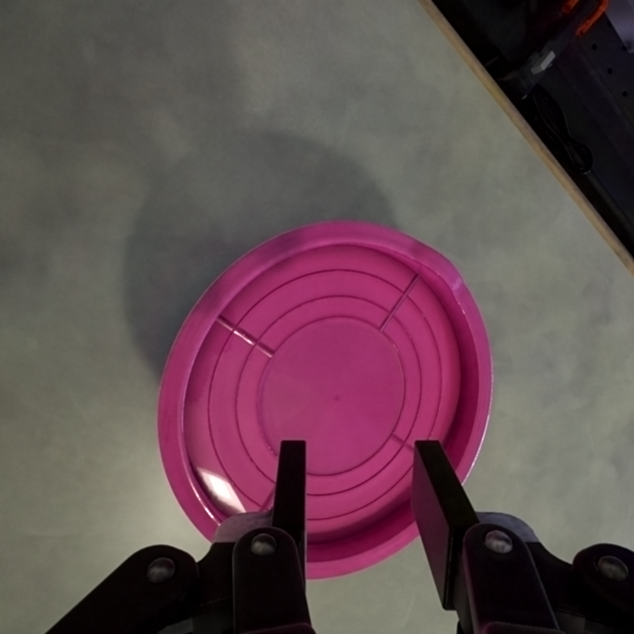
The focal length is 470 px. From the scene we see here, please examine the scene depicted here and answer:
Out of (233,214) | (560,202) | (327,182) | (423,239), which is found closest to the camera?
(233,214)

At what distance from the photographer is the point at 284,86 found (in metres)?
0.28

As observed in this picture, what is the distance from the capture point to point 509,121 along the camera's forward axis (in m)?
0.35

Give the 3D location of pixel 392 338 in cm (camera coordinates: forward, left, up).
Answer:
(25.0, -4.0, -1.1)

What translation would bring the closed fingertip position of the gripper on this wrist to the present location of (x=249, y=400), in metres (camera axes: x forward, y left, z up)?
(0.088, 0.045, 0.004)

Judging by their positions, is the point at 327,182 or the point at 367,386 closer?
the point at 367,386

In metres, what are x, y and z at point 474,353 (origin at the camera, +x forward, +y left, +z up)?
(0.254, -0.085, -0.020)

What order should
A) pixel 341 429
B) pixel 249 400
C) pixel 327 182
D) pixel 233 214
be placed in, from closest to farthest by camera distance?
1. pixel 249 400
2. pixel 341 429
3. pixel 233 214
4. pixel 327 182

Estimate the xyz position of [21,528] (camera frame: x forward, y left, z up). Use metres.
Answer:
(0.260, 0.163, -0.117)

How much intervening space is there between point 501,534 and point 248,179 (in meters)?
0.24

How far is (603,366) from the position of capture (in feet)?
1.40

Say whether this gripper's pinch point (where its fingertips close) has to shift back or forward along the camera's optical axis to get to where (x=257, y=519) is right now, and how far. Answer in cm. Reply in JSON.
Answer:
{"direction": "back", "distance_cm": 3.1}

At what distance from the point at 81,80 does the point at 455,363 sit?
9.92 inches

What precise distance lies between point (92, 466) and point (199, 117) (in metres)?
0.21

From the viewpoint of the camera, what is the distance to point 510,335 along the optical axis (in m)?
0.38

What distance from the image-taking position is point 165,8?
0.26 metres

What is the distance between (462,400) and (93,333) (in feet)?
0.69

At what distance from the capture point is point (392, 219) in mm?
325

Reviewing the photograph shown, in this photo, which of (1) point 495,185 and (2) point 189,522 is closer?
(2) point 189,522

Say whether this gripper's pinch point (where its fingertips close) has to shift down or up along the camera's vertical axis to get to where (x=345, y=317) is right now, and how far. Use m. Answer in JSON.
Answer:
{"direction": "up", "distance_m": 0.043}

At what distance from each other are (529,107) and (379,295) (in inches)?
10.58

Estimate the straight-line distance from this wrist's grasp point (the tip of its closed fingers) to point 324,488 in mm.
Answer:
119

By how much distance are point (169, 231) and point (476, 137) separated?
0.23 metres

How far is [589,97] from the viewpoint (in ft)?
1.31

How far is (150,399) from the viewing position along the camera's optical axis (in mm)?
278

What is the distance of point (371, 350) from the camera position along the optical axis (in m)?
0.25
